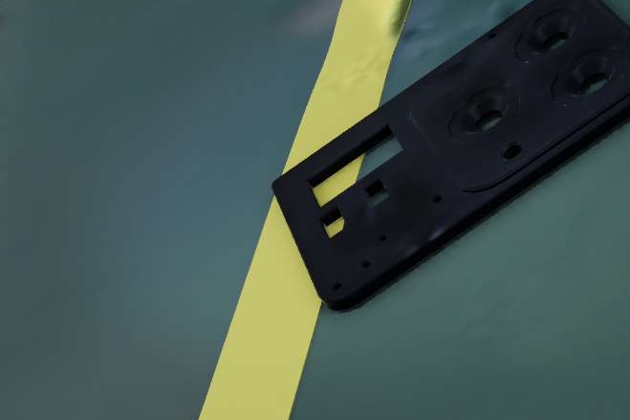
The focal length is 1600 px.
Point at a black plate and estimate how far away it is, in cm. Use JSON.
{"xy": [462, 176], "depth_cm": 28.9}
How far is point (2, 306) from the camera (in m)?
0.36
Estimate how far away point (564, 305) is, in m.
0.25
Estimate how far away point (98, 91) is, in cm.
41.6
